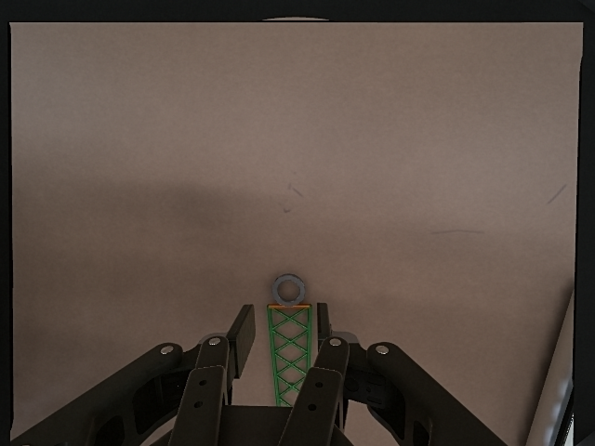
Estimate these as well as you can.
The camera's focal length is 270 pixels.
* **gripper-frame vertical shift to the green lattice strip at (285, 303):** 1.6 cm down.
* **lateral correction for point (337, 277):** Right.
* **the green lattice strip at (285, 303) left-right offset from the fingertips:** 0.6 cm left.
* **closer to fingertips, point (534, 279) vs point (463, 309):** Point (463, 309).
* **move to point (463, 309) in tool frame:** 13.7 cm right, 2.1 cm down, 6.0 cm forward.
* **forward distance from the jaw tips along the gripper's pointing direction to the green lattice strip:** 5.4 cm.
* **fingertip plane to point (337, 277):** 5.9 cm.
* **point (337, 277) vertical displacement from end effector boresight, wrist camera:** 0.5 cm up.
